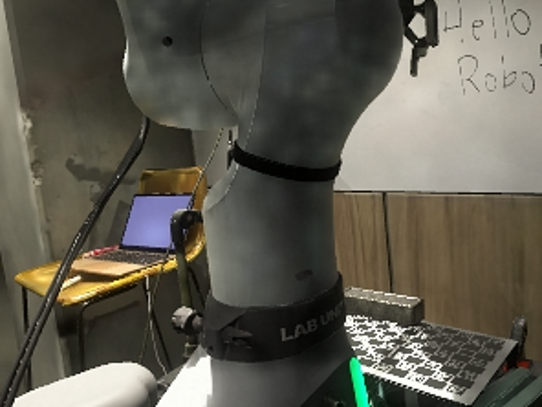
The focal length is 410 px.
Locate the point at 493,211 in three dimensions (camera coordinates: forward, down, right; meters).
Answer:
(1.003, 0.019, 0.565)

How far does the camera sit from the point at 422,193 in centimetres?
114.1

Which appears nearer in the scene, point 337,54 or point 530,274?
point 337,54

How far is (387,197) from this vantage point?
1.22 m

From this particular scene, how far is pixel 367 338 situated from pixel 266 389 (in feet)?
0.93

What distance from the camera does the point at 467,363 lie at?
1.515 ft

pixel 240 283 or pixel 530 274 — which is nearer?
pixel 240 283

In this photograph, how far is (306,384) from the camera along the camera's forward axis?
30.8cm

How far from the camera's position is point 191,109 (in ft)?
1.10

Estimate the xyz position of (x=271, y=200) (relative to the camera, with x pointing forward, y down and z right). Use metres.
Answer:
(0.299, -0.003, 0.002)

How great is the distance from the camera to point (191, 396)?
0.31 meters

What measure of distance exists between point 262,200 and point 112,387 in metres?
0.30

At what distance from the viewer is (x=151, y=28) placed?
294mm

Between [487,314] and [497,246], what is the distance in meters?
0.19

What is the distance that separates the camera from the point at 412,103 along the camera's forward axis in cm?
109.1

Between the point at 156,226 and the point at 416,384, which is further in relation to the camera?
the point at 156,226

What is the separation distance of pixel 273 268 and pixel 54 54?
1.46 meters
